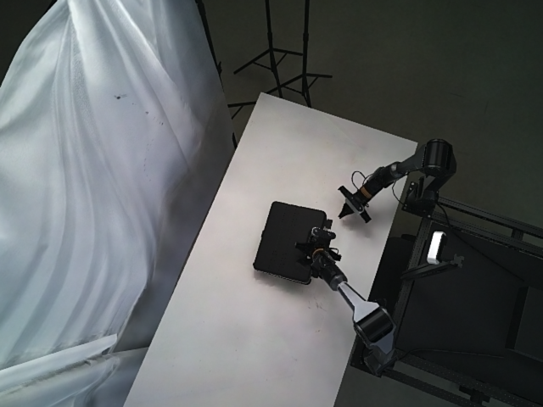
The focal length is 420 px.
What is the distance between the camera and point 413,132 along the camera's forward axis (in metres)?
2.494

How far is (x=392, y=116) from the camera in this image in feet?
8.300

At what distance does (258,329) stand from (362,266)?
45.3cm

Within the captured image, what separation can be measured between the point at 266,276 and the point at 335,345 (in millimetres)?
349

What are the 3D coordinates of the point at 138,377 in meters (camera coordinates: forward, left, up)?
(1.498, 0.479, -0.629)

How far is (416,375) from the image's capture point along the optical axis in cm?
213.1

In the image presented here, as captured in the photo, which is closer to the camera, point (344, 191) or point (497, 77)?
point (344, 191)

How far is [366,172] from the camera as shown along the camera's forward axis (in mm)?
1665

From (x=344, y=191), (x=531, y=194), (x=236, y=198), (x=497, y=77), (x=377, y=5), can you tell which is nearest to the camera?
(x=344, y=191)

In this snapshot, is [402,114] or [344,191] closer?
[344,191]

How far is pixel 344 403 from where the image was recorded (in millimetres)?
2113

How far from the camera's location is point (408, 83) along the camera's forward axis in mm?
2585

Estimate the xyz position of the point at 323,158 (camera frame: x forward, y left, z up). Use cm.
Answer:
(169.1, -21.2, 18.5)

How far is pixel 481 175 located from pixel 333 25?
1.327 meters

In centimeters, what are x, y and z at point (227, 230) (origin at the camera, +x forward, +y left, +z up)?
(163.0, 17.1, -10.5)

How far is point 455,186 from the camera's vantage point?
7.845 ft

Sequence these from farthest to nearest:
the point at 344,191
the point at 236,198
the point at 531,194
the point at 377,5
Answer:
the point at 377,5 > the point at 531,194 > the point at 236,198 > the point at 344,191

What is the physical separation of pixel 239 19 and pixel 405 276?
208.9cm

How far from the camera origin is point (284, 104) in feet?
5.793

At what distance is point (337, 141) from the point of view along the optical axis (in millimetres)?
1708

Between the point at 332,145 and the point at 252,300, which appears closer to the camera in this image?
the point at 252,300

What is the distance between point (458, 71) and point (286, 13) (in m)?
1.170

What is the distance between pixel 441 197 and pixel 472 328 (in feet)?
1.620
